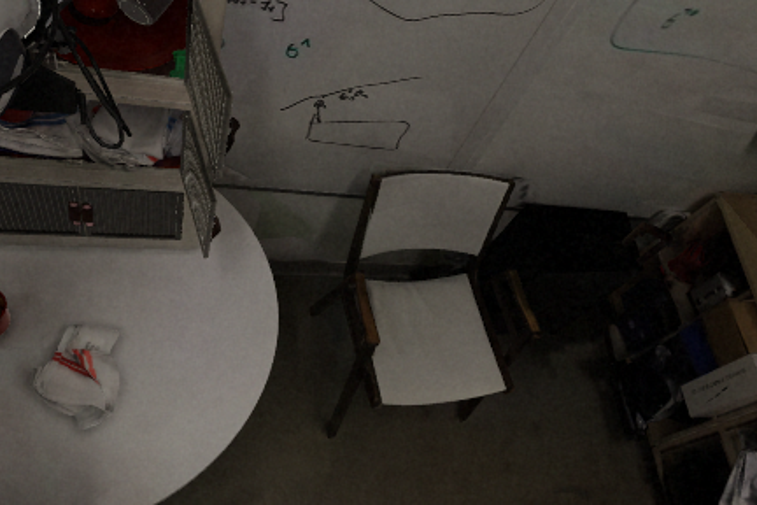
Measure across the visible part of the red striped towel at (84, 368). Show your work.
Real size: about 16.3 cm
Opposite edges: (58, 345), (117, 397)
Size in pixels = sqrt((117 - 58)^2 + (397 - 345)^2) = 79 px
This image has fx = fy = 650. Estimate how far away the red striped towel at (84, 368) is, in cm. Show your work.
Distance = focal length * real size / size in pixels = 650 * 16.3 / 79 = 134.1 cm
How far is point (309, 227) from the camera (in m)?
2.175
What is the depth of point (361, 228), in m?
1.936
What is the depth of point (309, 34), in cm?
141.2
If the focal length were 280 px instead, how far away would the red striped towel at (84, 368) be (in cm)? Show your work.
Distance = focal length * real size / size in pixels = 280 * 16.3 / 79 = 57.8 cm
